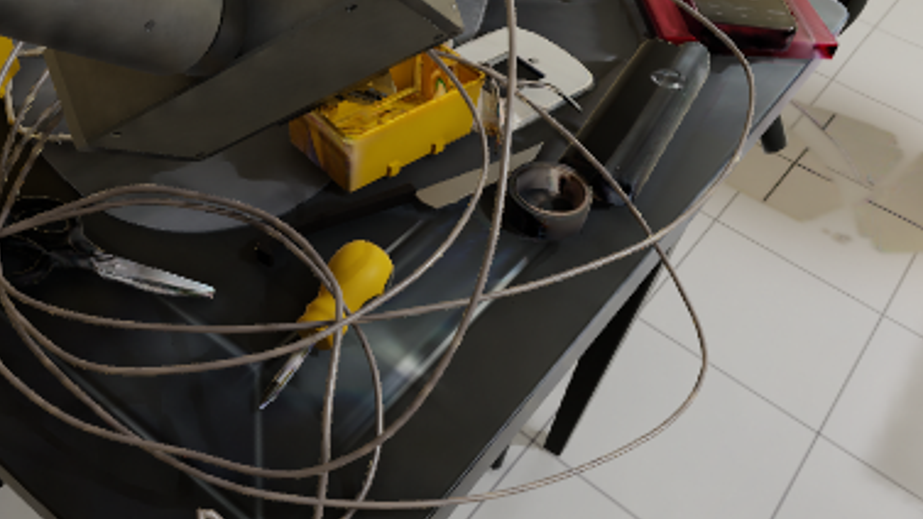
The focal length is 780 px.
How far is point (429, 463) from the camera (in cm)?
35.5
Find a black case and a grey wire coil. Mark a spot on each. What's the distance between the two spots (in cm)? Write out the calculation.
Black case: at (637, 140), depth ≈ 47.2 cm
Grey wire coil: at (130, 436), depth ≈ 31.6 cm
Offset across the image ≈ 29.8 cm
Depth offset = 47.2 - 31.6 = 15.6 cm
Distance = sqrt(offset across the image^2 + depth offset^2) = sqrt(29.8^2 + 15.6^2) = 33.6 cm
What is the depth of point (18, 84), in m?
0.49
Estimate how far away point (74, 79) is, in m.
0.32
